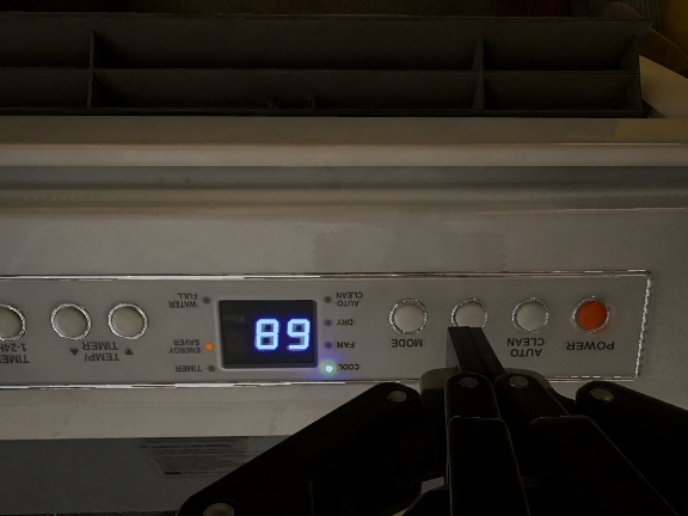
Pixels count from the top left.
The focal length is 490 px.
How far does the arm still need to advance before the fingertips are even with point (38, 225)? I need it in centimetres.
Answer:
3.2 cm.
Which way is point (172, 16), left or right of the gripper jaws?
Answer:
Left.
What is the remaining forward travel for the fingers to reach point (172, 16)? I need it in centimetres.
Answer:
9.8 cm.
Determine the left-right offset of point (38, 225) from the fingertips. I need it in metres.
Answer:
Left by 0.160 m.
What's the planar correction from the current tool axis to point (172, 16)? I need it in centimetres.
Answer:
Left by 12.6 cm and up by 12.7 cm.
